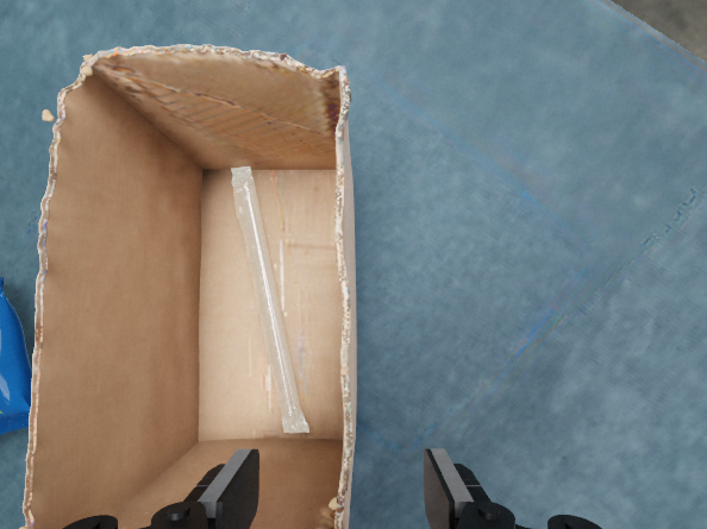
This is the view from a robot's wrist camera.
The point at [69, 93] or the point at [310, 432]: which one is nearer the camera?
That's the point at [69, 93].
In this picture, how far from the camera is the point at [319, 88]? Answer in cm. No need to be exact.
Approximately 19 centimetres.
I wonder if the point at [44, 300] is further away from the camera than the plastic tube at [291, 421].
no
